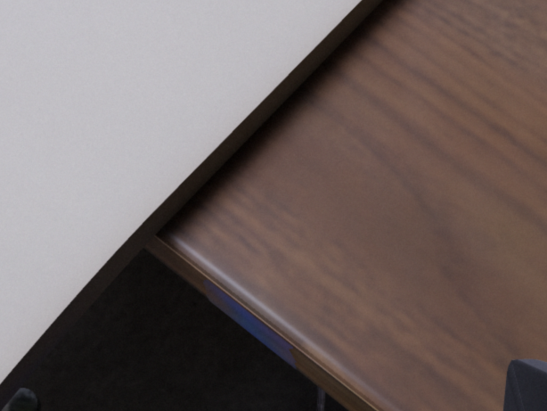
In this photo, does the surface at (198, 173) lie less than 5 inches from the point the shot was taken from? no
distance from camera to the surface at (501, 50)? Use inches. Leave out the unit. 10
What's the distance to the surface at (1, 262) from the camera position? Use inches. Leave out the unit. 8
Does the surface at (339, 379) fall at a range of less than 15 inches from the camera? yes
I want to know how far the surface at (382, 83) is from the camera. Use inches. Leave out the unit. 10
